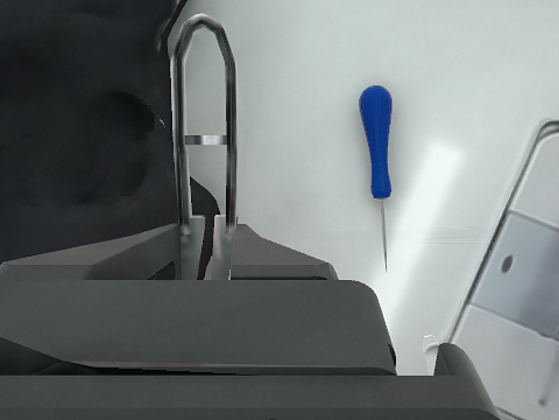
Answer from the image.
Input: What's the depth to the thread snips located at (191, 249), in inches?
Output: 6.7
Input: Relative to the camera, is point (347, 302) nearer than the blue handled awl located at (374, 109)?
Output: Yes
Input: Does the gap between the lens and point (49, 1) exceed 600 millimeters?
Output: No
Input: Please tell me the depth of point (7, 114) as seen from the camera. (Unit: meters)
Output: 0.279
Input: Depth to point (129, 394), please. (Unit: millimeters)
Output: 69
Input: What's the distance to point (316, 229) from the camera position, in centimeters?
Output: 35.0
